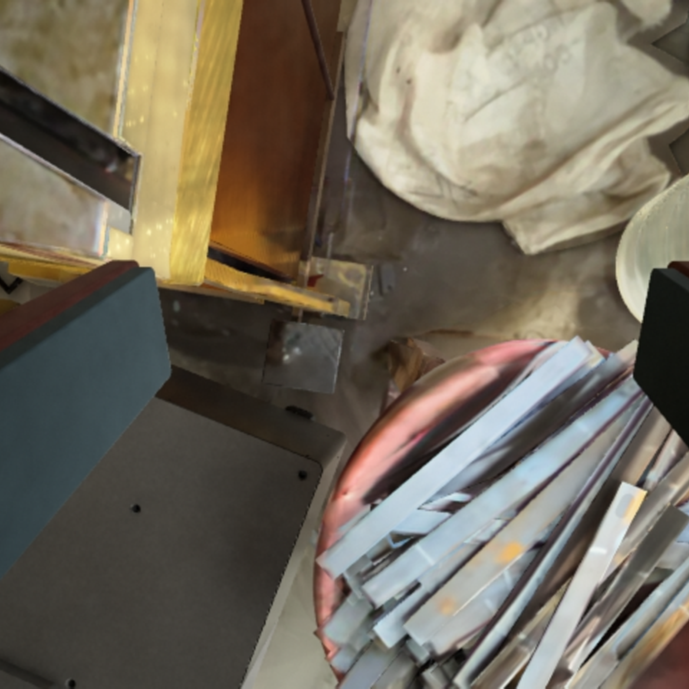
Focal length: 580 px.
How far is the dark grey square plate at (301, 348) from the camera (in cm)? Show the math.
Real span: about 11.5 cm
Endpoints: (267, 343), (339, 354)
Apparent span = sqrt((339 - 267)^2 + (354 - 343)^2) = 73 px
Distance = focal length * real span / apparent span = 580 * 11.5 / 73 = 91.4 cm
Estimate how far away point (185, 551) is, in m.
0.660
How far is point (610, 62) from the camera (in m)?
0.953
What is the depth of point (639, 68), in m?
0.964
